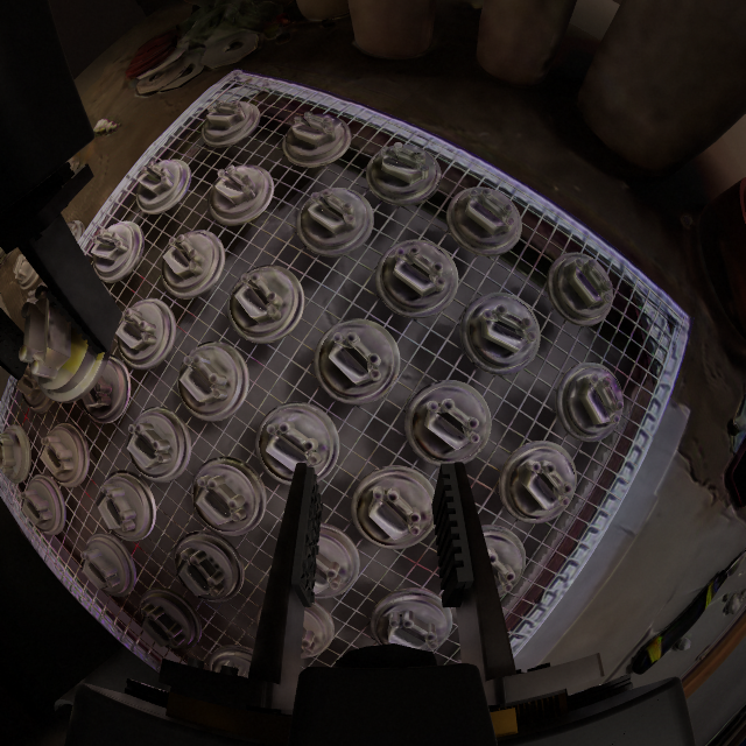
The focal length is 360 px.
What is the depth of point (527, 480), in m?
0.242
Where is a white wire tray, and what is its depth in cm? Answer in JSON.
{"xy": [657, 316], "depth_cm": 27.3}
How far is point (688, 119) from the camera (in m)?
0.228
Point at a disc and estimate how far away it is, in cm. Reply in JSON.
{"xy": [447, 419], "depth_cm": 26.6}
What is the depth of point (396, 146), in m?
0.266
